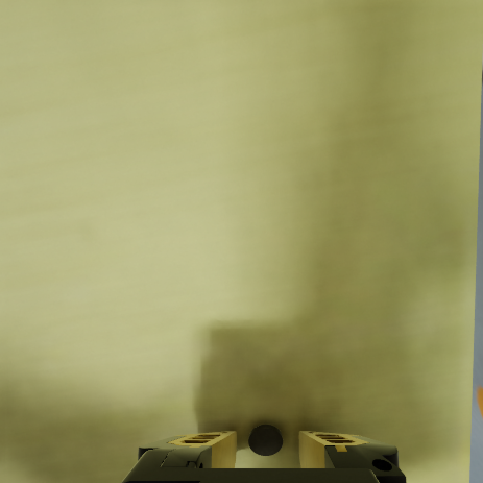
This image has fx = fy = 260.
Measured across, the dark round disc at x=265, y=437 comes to 1.9 cm.
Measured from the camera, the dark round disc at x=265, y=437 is 14.2 cm away.
